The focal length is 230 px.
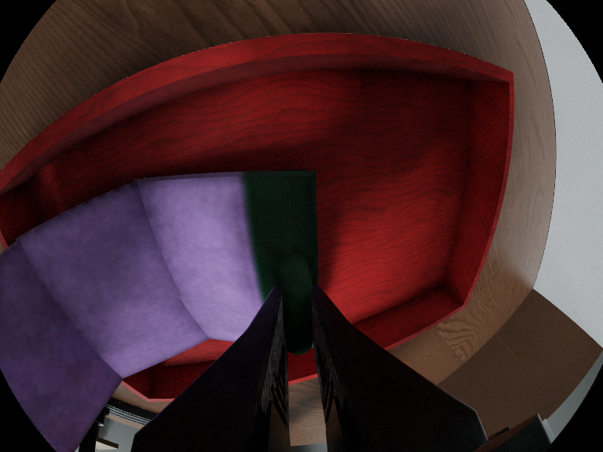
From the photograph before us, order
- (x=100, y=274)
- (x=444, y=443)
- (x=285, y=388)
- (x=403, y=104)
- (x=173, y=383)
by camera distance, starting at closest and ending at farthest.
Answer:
1. (x=444, y=443)
2. (x=285, y=388)
3. (x=100, y=274)
4. (x=403, y=104)
5. (x=173, y=383)

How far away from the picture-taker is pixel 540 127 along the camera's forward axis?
0.155 metres

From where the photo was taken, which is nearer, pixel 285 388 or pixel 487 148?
pixel 285 388

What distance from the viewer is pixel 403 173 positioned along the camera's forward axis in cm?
12.9

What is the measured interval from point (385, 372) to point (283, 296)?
48 millimetres

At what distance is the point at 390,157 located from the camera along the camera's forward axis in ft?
0.399

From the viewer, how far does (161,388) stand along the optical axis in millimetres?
138

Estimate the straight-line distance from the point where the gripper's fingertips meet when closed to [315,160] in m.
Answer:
0.066

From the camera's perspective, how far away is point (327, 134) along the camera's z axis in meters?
0.107

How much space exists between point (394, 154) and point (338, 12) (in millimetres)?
87

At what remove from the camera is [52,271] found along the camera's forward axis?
0.067 m

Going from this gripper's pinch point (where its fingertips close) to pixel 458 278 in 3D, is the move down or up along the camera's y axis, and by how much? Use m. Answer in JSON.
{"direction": "down", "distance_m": 0.020}

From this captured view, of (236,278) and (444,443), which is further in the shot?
(236,278)

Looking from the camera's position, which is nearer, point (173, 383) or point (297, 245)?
point (297, 245)

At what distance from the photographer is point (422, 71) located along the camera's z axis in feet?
0.326

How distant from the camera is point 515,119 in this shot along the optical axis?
0.139 m

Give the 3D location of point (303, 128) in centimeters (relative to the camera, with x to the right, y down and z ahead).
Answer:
(0.1, -4.7, 10.3)

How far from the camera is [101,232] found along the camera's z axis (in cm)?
8.1

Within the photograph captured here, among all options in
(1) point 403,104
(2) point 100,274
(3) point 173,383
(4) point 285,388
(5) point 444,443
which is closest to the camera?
(5) point 444,443

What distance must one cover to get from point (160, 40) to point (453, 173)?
197 mm

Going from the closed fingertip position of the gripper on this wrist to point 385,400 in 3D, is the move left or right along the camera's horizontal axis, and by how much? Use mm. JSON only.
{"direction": "right", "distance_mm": 16}

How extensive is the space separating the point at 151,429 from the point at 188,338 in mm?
127

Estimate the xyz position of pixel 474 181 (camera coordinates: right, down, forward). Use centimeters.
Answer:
(13.0, -3.3, 13.6)

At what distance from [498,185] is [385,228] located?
90mm

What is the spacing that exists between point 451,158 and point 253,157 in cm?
13.3

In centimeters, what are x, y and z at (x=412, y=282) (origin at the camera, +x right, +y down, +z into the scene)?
(9.8, 5.0, 18.3)

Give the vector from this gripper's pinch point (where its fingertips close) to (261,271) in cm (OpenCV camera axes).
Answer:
(-1.4, -1.1, -0.3)
